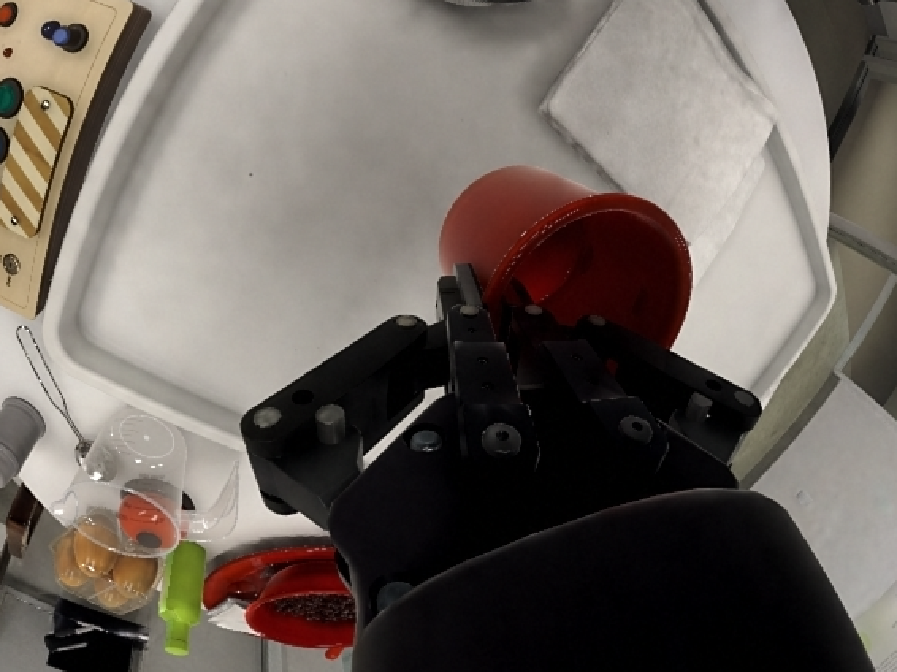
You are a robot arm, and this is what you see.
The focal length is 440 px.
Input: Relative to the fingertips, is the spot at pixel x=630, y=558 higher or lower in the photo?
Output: lower
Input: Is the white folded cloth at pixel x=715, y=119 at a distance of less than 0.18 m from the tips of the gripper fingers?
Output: no
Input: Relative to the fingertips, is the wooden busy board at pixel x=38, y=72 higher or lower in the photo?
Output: higher
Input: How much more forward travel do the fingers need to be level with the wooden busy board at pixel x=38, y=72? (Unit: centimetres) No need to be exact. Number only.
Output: 4
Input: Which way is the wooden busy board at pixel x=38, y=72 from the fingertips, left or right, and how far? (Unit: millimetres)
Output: left by 210
